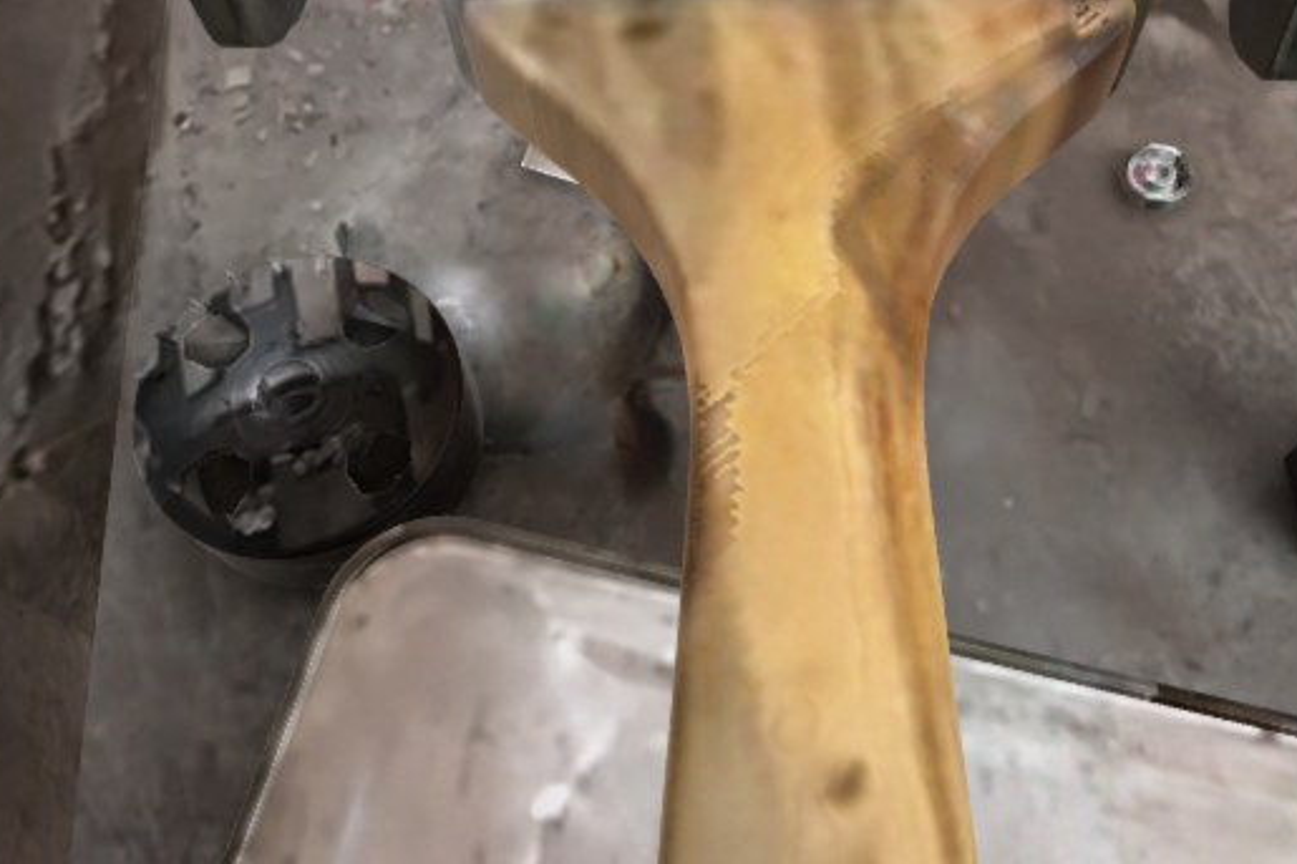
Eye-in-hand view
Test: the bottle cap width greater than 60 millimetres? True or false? False
